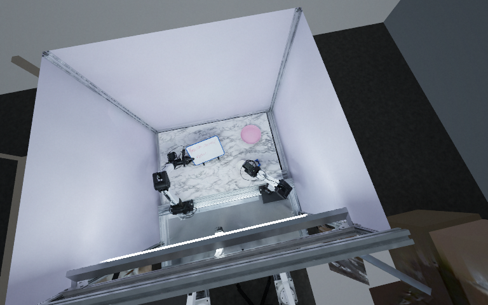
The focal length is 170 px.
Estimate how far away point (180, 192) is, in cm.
151.3
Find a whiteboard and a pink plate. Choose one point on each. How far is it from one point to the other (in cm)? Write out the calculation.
Whiteboard: at (215, 148), depth ≈ 151.7 cm
Pink plate: at (251, 133), depth ≈ 164.1 cm
Difference in the image plane ≈ 37.3 cm
Depth difference = 164.1 - 151.7 = 12.4 cm
Distance = √(difference in the image plane² + depth difference²) = √(37.3² + 12.4²) = 39.3 cm
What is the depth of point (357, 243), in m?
0.485
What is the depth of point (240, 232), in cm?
68.1
